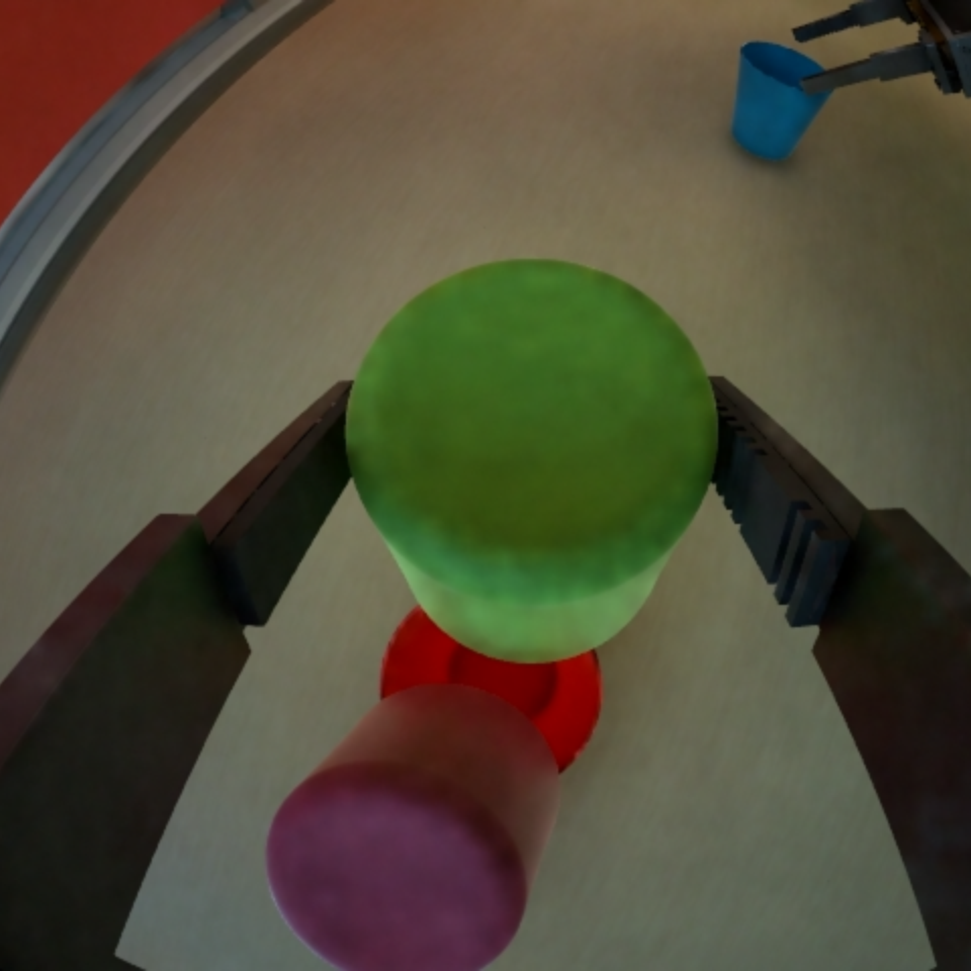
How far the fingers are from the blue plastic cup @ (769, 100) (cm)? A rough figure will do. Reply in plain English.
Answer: From the end effector fingertips to the blue plastic cup @ (769, 100) it is 37 cm.
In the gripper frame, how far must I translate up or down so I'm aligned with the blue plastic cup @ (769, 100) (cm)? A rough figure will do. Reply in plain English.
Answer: In the end effector's frame, the vertical correction needed to align with the blue plastic cup @ (769, 100) is 14 cm up.
